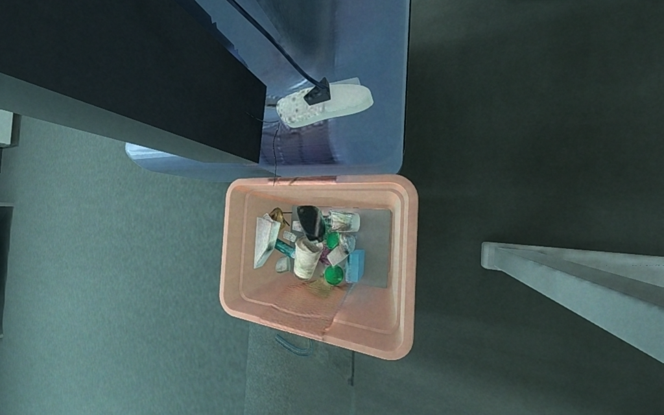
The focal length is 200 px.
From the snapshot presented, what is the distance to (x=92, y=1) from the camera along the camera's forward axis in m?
0.161

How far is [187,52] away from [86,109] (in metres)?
0.119

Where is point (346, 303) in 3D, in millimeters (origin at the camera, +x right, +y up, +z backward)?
(34, -222, -457)

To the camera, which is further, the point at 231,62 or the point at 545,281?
the point at 545,281

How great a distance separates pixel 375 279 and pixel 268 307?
0.281m

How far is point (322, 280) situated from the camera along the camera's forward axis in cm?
53.1

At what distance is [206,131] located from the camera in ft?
0.848

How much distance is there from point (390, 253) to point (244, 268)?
0.430 m

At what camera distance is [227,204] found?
1.494ft

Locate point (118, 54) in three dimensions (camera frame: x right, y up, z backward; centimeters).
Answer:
(-19.2, 13.8, -17.7)

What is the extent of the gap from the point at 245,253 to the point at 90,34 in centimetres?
41.8

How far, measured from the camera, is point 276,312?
16.84 inches

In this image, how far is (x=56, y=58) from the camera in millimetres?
147

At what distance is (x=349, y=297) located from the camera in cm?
48.1

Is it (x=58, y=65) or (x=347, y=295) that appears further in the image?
(x=347, y=295)

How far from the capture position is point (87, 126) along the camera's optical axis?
230 mm

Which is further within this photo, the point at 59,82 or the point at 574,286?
the point at 574,286
